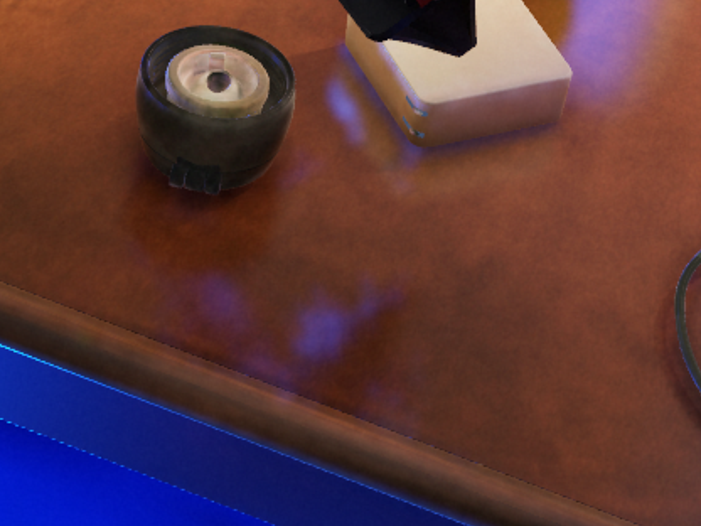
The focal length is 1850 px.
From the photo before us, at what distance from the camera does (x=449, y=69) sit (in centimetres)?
78.7

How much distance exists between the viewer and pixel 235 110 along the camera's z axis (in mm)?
728

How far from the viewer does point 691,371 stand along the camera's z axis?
0.71m

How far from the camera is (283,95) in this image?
0.74 metres

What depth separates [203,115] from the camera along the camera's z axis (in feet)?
2.36

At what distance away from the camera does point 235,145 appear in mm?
726

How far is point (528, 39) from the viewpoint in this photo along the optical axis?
2.658 feet

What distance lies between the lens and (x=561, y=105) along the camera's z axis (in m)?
0.81
